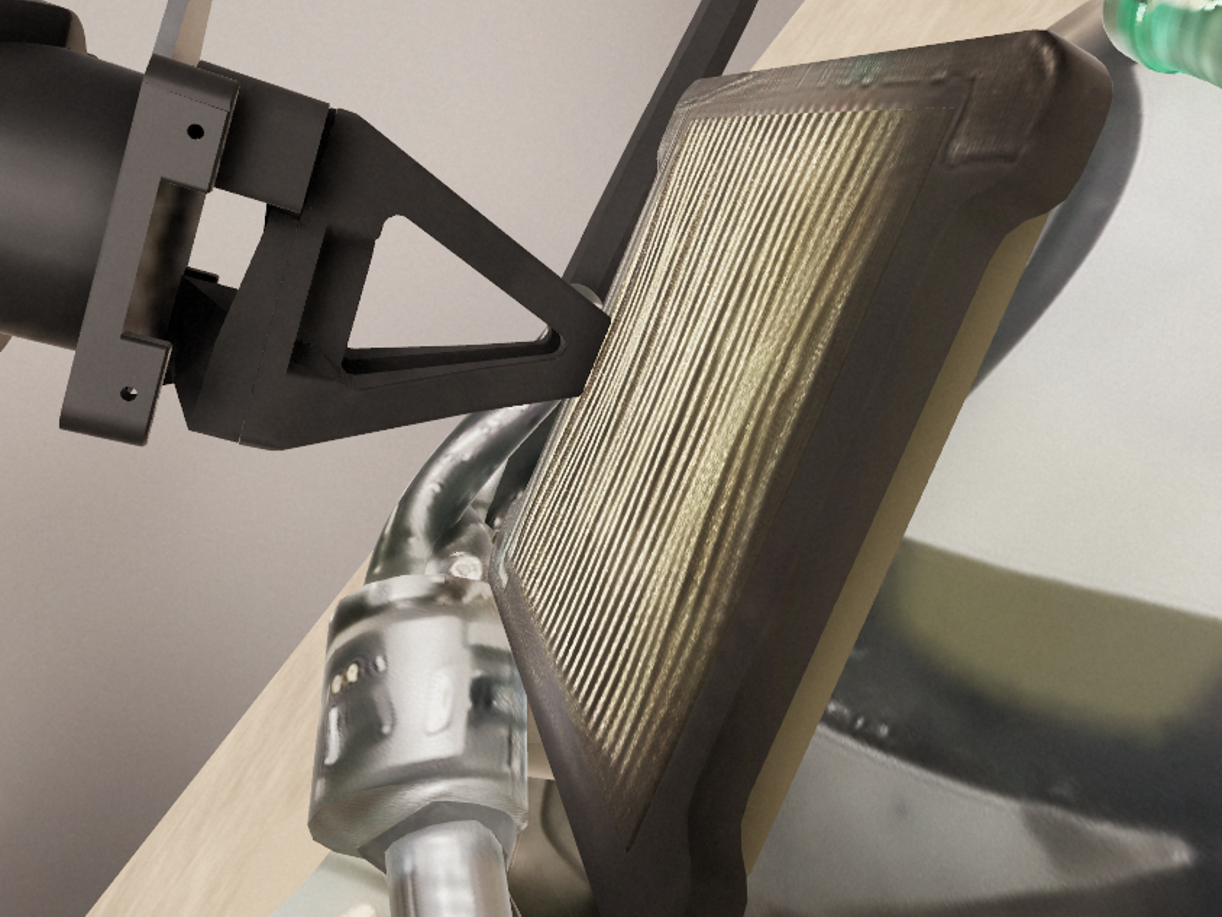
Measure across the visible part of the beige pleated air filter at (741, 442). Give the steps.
Actual span ≈ 12.9 cm
Edge pixels: (569, 823), (921, 46)
Apparent span = sqrt((921 - 569)^2 + (823 - 46)^2) = 853 px
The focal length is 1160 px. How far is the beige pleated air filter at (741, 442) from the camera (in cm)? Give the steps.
Depth = focal length * actual span / apparent span = 1160 * 12.9 / 853 = 17.5 cm
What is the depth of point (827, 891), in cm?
26.5
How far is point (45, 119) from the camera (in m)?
0.204
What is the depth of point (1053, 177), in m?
0.133
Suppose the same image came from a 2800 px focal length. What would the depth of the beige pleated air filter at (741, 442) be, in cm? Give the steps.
Depth = focal length * actual span / apparent span = 2800 * 12.9 / 853 = 42.3 cm
